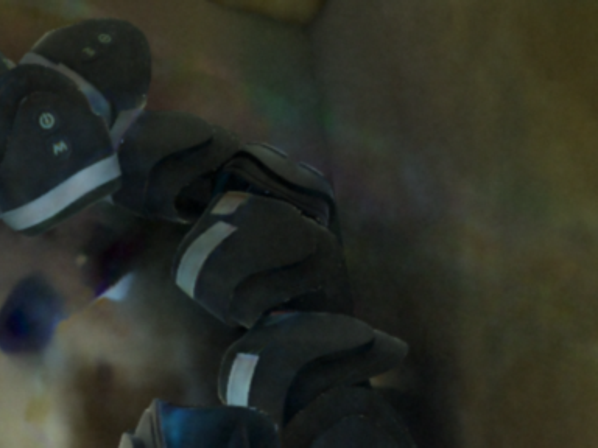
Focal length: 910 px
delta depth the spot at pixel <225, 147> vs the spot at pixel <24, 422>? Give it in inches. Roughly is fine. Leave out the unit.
3

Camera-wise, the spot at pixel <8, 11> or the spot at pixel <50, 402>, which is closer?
spot at pixel <50, 402>

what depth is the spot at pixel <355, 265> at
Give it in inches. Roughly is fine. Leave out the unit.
16

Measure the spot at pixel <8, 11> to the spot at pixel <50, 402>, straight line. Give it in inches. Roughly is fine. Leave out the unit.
10

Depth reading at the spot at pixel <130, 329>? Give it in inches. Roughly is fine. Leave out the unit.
14

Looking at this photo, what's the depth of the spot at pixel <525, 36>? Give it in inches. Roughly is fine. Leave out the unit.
12

